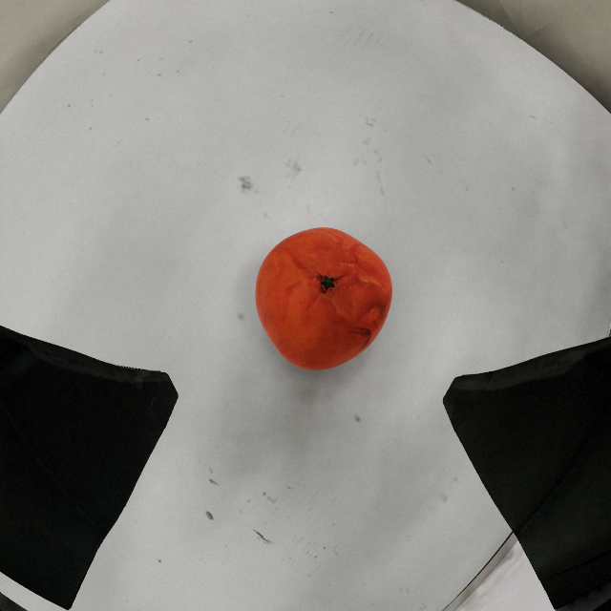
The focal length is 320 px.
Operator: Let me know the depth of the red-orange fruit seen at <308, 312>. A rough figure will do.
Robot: 12 cm.
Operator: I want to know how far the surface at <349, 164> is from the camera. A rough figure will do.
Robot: 20 cm.
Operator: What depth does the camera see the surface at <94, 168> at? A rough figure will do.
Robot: 20 cm.
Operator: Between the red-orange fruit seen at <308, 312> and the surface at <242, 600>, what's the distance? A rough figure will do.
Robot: 24 cm.
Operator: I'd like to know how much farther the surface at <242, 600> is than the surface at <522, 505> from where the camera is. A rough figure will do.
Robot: 11 cm.
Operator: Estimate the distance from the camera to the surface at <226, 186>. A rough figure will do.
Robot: 20 cm.
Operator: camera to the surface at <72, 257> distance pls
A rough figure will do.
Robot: 19 cm.
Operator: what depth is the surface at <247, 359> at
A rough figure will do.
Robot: 19 cm.
